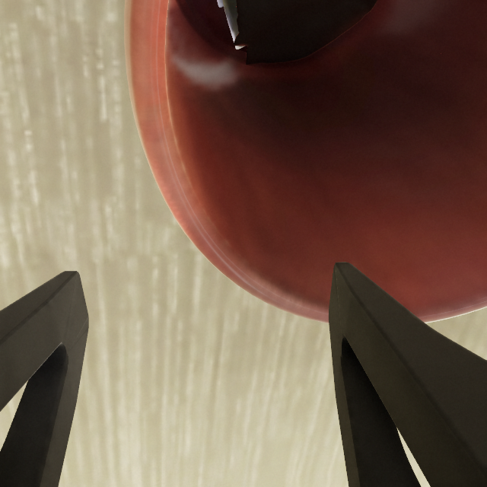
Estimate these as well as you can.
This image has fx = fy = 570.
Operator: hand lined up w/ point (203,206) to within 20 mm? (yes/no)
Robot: no
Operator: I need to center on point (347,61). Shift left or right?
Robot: right
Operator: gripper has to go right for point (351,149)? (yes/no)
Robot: yes
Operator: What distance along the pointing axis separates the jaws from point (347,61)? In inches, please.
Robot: 15.9 in
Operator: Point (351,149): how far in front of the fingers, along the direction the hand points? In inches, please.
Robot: 11.6 in
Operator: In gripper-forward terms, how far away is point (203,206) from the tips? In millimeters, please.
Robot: 117 mm
